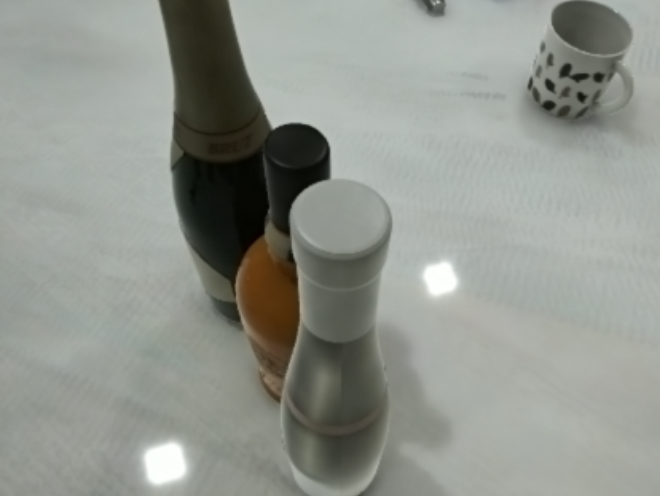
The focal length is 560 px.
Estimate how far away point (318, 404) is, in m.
0.265
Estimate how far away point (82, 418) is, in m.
0.434
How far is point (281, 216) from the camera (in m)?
0.281
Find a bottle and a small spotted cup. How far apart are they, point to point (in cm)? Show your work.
Bottle: at (340, 308), depth: about 19.6 cm
Small spotted cup: at (573, 70), depth: about 60.2 cm
Gap across the image: about 33.3 cm
Depth gap = 60.2 - 19.6 = 40.6 cm
Distance = sqrt(gap across the image^2 + depth gap^2) = sqrt(33.3^2 + 40.6^2) = 52.5 cm
